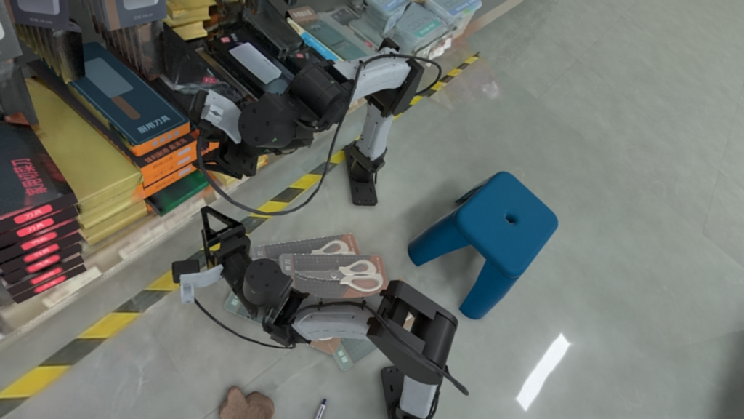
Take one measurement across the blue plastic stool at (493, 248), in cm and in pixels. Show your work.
Real span ~ 21.0 cm
Endpoints: (455, 208), (520, 276)
Span in pixels = sqrt((520 - 455)**2 + (276 - 208)**2) = 94 px
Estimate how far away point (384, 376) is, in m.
0.914
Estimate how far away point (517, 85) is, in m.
1.719
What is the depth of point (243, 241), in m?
0.727
